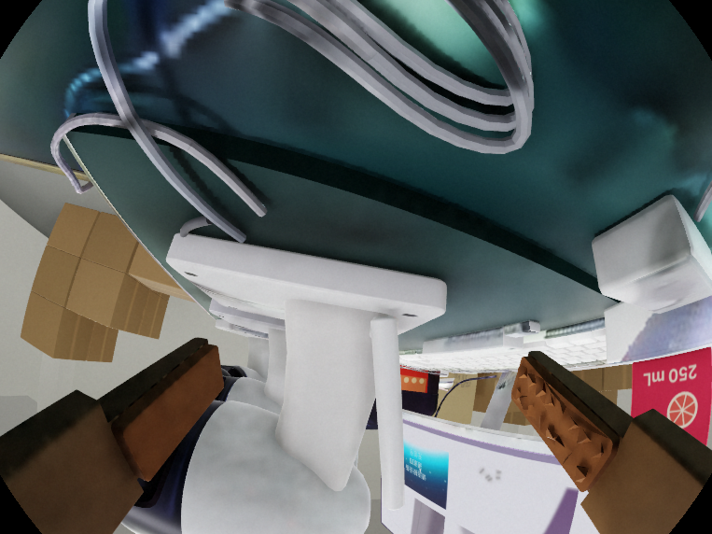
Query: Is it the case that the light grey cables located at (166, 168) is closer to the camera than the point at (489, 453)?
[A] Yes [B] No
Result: [A]
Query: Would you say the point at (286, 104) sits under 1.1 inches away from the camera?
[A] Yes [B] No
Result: [B]
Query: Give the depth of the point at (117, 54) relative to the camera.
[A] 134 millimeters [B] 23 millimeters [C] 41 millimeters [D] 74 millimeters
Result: [C]
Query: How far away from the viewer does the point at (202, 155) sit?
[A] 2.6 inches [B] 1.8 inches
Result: [A]
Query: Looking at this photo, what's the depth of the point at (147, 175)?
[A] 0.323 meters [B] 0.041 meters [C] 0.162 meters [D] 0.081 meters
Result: [D]
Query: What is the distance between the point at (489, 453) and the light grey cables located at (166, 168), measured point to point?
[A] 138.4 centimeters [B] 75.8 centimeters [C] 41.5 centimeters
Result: [C]
